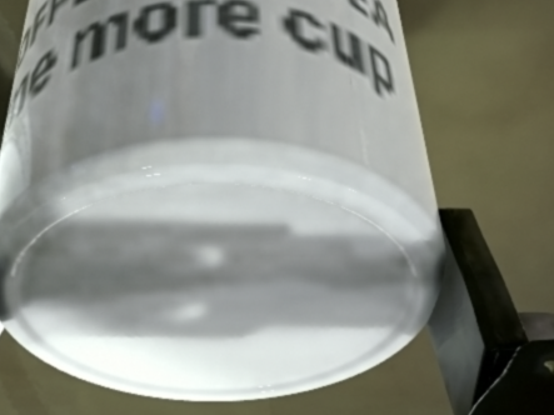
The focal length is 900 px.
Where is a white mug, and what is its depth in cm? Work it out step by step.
Position in the image: (191, 220)
Opposite edges: (3, 137), (423, 137)
Size in pixels = 423 − 3 = 420 px
Real size ≈ 7.1 cm
Distance = focal length × real size ÷ size in pixels = 900 × 7.1 ÷ 420 = 15.2 cm
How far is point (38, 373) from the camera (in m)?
0.40
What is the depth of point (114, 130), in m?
0.13
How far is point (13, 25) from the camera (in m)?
0.26
